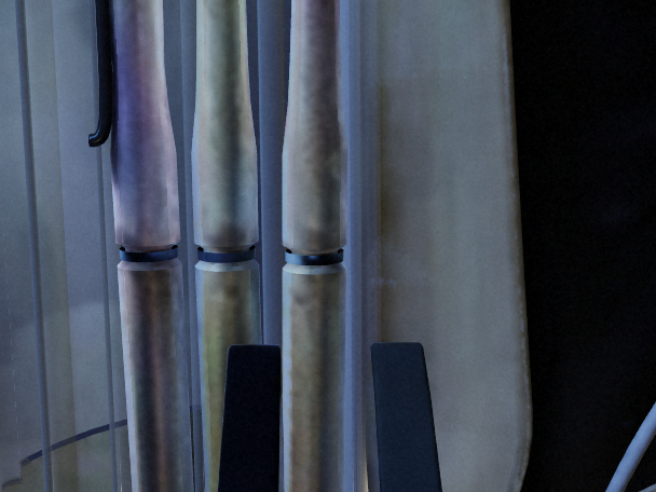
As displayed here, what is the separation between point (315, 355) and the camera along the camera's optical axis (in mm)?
155

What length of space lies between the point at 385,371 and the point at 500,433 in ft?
0.207

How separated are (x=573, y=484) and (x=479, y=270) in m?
0.051

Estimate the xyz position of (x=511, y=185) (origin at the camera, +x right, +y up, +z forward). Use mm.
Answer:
(33, 11, 172)

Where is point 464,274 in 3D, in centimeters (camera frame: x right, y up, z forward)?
(2.5, -0.5, 17.4)

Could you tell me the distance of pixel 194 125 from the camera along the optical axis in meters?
0.152

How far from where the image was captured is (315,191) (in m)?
0.150

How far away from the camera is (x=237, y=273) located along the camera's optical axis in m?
0.153

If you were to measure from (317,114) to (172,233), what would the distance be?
30 mm

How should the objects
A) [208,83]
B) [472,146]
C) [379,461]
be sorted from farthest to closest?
1. [472,146]
2. [208,83]
3. [379,461]

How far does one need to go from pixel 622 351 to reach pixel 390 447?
87 millimetres

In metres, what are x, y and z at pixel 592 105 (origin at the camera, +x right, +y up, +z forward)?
(0.049, 0.026, 0.178)

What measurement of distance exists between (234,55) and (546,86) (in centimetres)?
6.2

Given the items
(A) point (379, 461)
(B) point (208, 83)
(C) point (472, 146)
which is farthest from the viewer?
(C) point (472, 146)

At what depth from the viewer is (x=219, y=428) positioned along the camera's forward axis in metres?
0.158

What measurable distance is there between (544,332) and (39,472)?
98mm

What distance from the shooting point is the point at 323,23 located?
0.146 m

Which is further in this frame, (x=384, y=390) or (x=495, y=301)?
(x=495, y=301)

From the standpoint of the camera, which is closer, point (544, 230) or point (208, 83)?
point (208, 83)

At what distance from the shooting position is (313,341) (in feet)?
0.507

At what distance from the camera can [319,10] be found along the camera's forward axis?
0.478 ft

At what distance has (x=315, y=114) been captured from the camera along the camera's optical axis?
0.148 meters

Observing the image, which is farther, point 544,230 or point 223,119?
point 544,230
